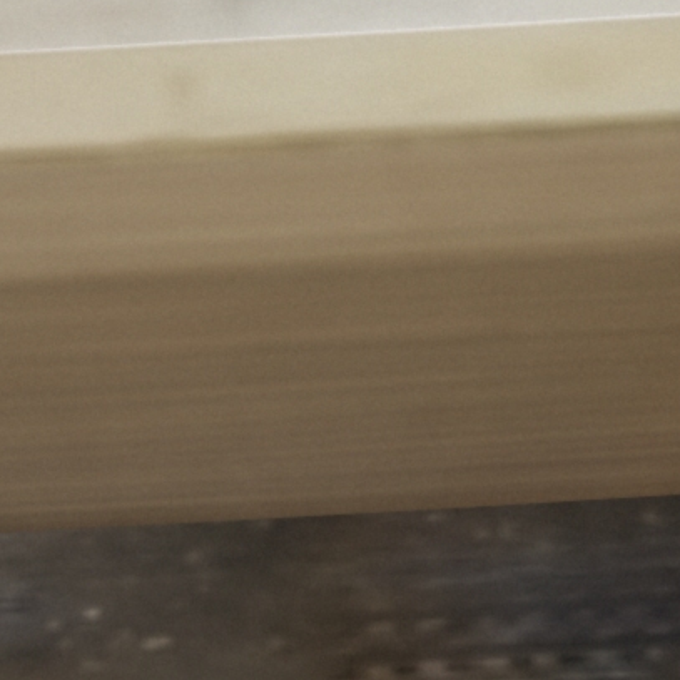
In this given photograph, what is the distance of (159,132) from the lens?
0.168 metres

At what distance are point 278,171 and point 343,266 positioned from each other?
0.082 ft

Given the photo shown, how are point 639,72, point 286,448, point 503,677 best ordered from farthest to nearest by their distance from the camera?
1. point 503,677
2. point 286,448
3. point 639,72

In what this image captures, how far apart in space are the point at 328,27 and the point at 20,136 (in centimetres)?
5.6

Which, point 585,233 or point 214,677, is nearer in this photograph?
point 585,233

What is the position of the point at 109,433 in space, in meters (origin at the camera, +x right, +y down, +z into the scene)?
(-0.039, 0.016, 0.238)

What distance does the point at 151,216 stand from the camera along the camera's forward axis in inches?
7.07

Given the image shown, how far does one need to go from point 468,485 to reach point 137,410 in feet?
0.229

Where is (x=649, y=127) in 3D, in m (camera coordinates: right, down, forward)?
(0.038, -0.026, 0.167)

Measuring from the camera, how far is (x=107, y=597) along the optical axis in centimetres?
57.0

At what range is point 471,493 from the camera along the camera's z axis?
0.886 ft

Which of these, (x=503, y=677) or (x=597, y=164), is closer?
(x=597, y=164)

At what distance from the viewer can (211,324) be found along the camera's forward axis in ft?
0.675

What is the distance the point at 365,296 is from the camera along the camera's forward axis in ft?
0.658

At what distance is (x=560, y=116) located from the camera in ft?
0.548

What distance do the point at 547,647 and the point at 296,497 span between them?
1.006ft

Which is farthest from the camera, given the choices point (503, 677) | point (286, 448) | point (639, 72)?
point (503, 677)

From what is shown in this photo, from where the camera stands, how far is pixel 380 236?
18.6cm

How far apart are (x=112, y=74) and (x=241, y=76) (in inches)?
0.63

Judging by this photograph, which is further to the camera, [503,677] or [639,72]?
[503,677]

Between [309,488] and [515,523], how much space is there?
12.58 inches

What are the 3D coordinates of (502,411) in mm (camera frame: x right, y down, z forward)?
(28, 12, 238)

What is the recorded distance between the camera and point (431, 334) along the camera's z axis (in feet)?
0.695
